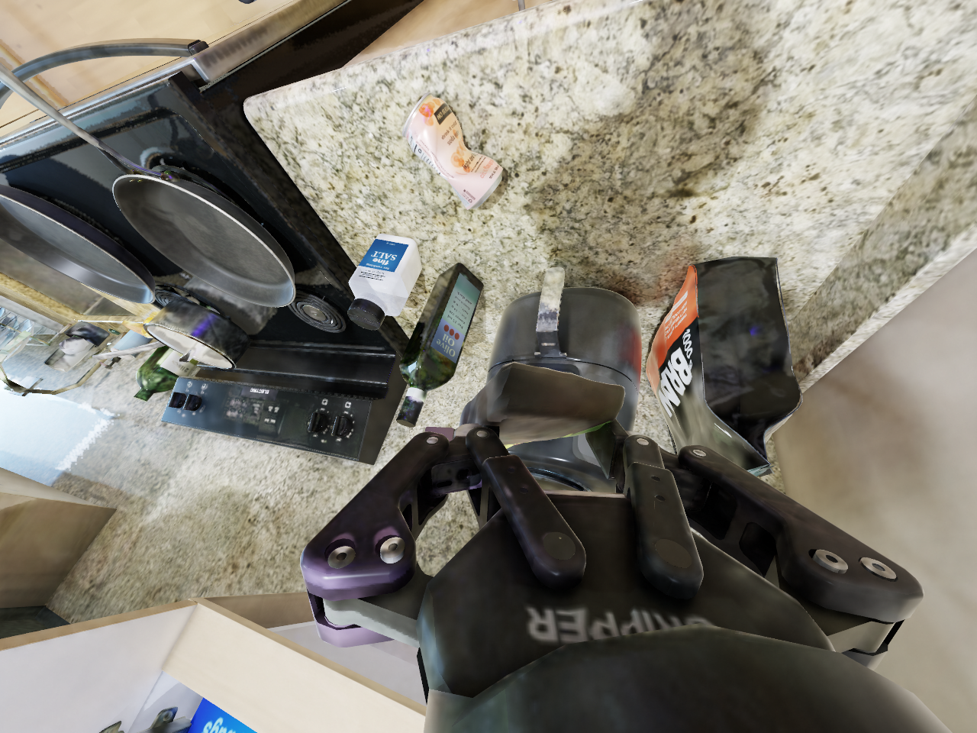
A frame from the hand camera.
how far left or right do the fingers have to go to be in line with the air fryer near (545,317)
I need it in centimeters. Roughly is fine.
Close to 5 cm to the right.
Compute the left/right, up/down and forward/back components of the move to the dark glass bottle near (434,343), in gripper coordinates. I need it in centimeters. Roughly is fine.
It's 12 cm to the left, 4 cm down and 33 cm forward in the gripper's frame.
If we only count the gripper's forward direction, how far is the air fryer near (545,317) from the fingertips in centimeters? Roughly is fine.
Looks like 30 cm.
